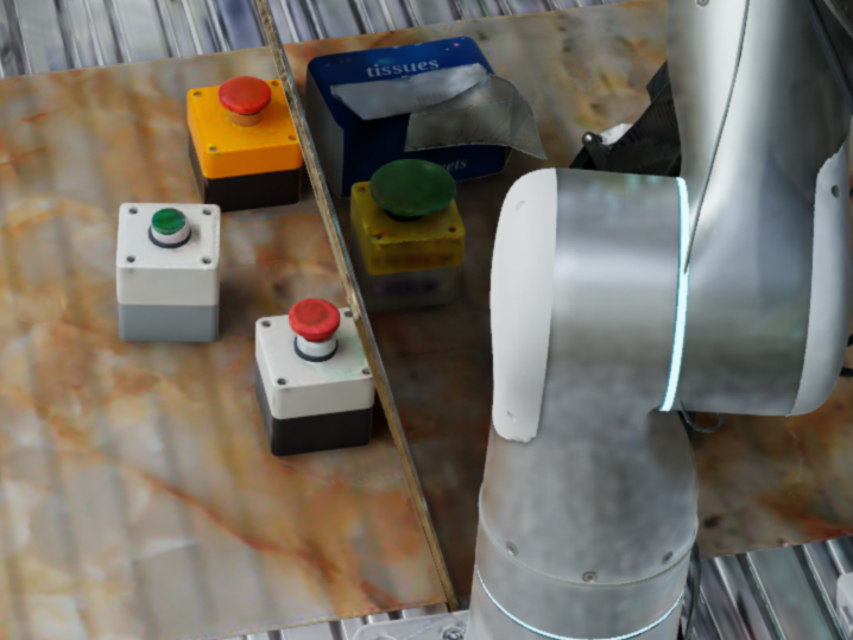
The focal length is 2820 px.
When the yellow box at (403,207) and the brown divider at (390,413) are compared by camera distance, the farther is the yellow box.
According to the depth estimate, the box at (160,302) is 2.0 m from the camera.
